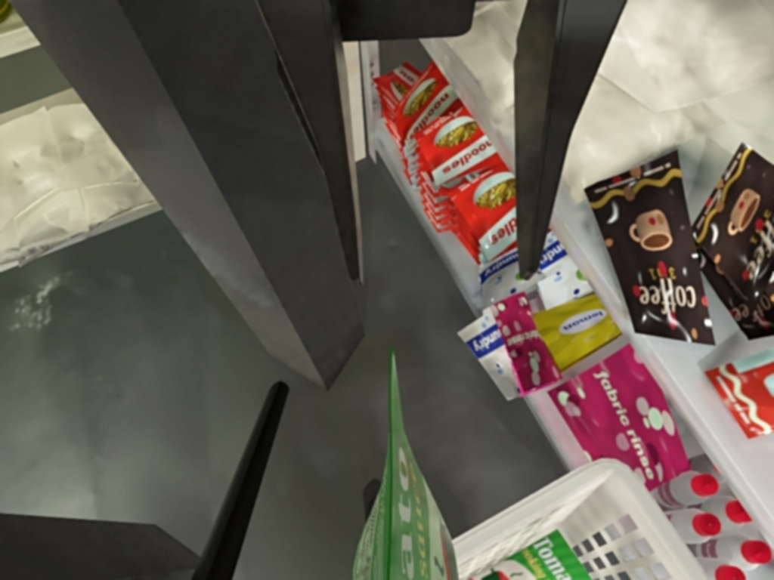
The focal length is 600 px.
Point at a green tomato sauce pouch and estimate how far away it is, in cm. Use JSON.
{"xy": [394, 526], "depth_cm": 13.1}
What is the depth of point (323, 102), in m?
0.139
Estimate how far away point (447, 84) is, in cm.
102.6
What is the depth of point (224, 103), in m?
0.472
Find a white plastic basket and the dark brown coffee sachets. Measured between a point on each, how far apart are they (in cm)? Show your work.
White plastic basket: pixel (593, 506), depth ≈ 52.8 cm
Dark brown coffee sachets: pixel (660, 297), depth ≈ 60.1 cm
Difference in the image plane ≈ 20.4 cm
Depth difference = 60.1 - 52.8 = 7.3 cm
Distance = sqrt(difference in the image plane^2 + depth difference^2) = sqrt(20.4^2 + 7.3^2) = 21.7 cm
